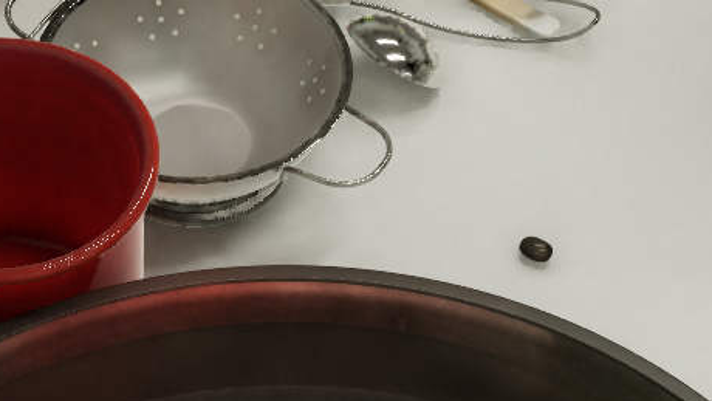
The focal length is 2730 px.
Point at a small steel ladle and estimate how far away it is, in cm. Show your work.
Position in the image: (392, 33)
Opposite edges: (356, 17), (444, 75)
Size in the image = √((444 - 356)² + (75 - 17)²) = 105 px
Physical size ≈ 3.4 cm
Distance = focal length × physical size / size in the image = 2730 × 3.4 / 105 = 88.4 cm
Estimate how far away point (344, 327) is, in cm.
76.6
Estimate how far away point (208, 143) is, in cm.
85.9
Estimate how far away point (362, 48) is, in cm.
86.8
